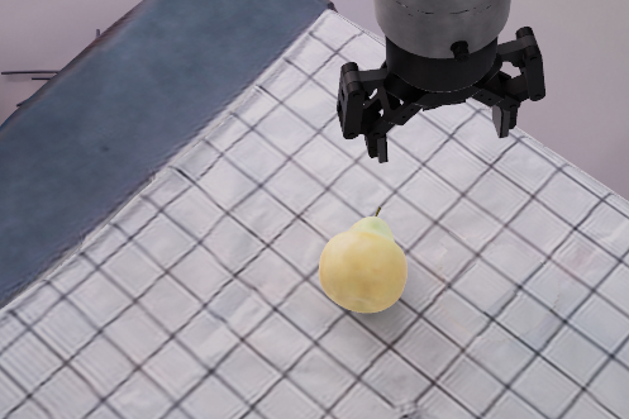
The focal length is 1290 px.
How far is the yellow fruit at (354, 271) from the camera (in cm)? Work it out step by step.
Actual size ≈ 7.3 cm
Opposite edges: (322, 288), (401, 248)
Size in the image = √((401 − 322)² + (288 − 248)²) = 89 px
Distance from the camera = focal length × actual size / size in the image = 1290 × 7.3 / 89 = 105.8 cm
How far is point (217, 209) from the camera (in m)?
1.165
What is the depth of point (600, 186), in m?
1.162
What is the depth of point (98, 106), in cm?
123.3
